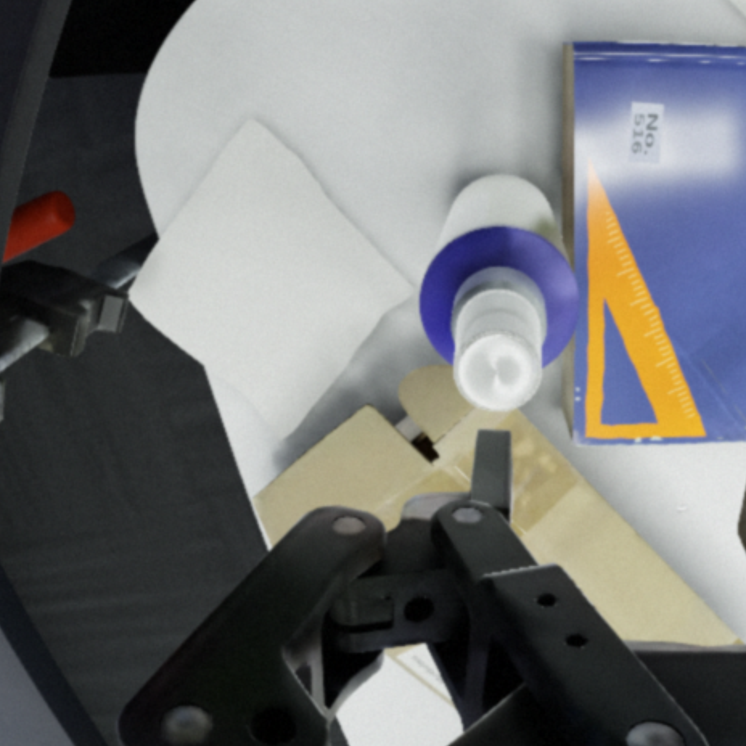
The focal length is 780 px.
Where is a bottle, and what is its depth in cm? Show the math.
Position in the image: (516, 221)
Edges: (428, 267), (573, 272)
Apparent size = sqrt((573 - 428)^2 + (272 - 267)^2) = 145 px
Actual size: about 4.5 cm
Distance = focal length * actual size / apparent size = 780 * 4.5 / 145 = 24.2 cm
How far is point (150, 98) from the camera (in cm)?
34.4
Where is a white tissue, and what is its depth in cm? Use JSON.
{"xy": [248, 317], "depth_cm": 38.8}
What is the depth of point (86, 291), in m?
0.315
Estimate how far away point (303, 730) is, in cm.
7.6
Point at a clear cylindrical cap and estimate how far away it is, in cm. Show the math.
Position in the image: (487, 373)
Edges: (454, 350), (541, 350)
Apparent size = 541 - 454 = 87 px
Actual size: about 2.1 cm
Distance = focal length * actual size / apparent size = 780 * 2.1 / 87 = 18.8 cm
